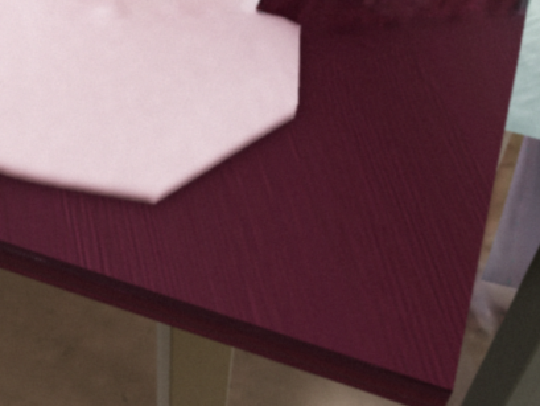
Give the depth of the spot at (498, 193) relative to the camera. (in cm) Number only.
171.1
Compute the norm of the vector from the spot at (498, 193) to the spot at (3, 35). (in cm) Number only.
116.3
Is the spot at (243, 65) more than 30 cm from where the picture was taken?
yes
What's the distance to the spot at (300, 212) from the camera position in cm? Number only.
63.7
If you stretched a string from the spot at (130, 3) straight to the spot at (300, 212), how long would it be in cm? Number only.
17.9
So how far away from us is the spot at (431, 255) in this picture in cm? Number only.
62.7
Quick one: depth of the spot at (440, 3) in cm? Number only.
74.5
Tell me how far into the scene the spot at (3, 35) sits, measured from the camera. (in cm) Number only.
66.5
